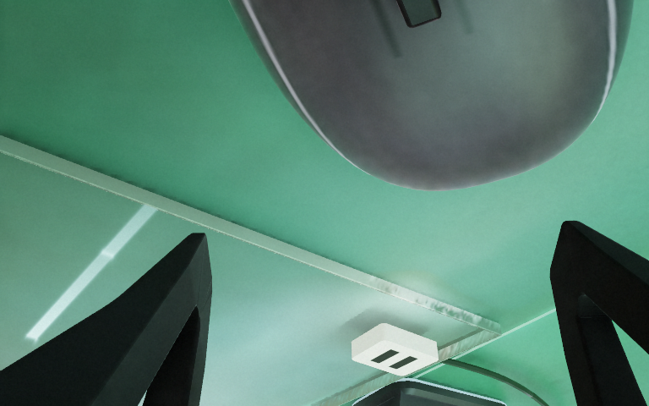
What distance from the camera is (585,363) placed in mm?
121

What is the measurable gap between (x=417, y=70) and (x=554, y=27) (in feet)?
0.075

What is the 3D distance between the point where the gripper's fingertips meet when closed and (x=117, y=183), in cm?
9.5

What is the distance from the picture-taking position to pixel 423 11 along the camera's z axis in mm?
106

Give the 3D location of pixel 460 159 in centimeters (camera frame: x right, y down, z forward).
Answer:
(2.6, -0.8, 13.3)

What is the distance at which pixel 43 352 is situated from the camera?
0.279 feet

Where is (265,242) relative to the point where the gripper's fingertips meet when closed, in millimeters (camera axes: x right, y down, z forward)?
(-30, 3, 83)

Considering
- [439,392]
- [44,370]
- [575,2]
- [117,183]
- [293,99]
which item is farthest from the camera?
[439,392]

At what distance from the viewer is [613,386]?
11.7 centimetres

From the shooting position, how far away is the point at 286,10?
0.367 feet

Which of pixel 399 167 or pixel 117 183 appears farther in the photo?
pixel 117 183

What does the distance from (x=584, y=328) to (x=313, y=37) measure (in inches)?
2.74

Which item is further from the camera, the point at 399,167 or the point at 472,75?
the point at 399,167

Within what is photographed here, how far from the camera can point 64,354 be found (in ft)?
0.277

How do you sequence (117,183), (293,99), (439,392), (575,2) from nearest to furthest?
(575,2) → (293,99) → (117,183) → (439,392)

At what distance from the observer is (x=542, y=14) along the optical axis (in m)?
0.109

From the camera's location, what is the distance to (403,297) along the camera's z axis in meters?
0.243

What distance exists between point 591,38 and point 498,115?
20 millimetres

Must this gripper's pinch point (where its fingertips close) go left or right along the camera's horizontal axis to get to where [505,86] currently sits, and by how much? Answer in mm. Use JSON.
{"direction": "right", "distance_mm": 20}

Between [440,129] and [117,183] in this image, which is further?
[117,183]

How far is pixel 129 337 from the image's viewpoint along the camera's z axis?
0.292 feet

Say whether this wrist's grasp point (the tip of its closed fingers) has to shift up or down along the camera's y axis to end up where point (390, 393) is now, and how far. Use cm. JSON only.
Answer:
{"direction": "down", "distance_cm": 7.5}

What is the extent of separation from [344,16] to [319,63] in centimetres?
1.1

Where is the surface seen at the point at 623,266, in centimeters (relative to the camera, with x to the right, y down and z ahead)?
(4.6, 1.0, 10.6)

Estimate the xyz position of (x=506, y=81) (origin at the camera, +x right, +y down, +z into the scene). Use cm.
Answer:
(3.1, -2.1, 11.7)

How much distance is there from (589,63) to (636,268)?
0.037 meters

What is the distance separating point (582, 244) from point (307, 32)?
60 millimetres
